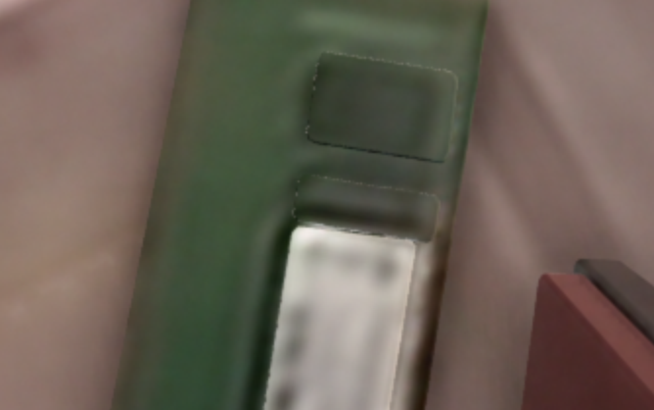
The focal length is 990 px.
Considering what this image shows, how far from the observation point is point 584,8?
0.343ft

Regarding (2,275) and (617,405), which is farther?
(2,275)

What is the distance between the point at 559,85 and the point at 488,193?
0.013 meters

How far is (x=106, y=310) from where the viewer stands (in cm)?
9.4

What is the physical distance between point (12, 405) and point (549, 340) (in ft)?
0.167

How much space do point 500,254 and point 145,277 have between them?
3.5cm

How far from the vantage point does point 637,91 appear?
0.341 feet

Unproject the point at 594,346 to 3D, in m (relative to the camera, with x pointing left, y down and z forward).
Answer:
(-0.017, 0.009, 0.063)

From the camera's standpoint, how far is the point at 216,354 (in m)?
0.093

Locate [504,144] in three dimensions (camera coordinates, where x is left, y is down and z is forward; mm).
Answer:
(-18, -6, 102)

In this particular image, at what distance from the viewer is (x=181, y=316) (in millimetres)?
93

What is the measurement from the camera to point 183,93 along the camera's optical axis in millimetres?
96

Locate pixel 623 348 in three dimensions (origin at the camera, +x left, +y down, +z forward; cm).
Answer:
(-1.8, 0.9, 6.1)

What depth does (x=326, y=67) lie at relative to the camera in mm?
97

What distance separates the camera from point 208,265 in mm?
94

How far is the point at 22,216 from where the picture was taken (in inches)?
3.72

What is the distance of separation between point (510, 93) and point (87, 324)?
1.89 inches

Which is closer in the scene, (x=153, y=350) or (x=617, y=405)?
(x=617, y=405)
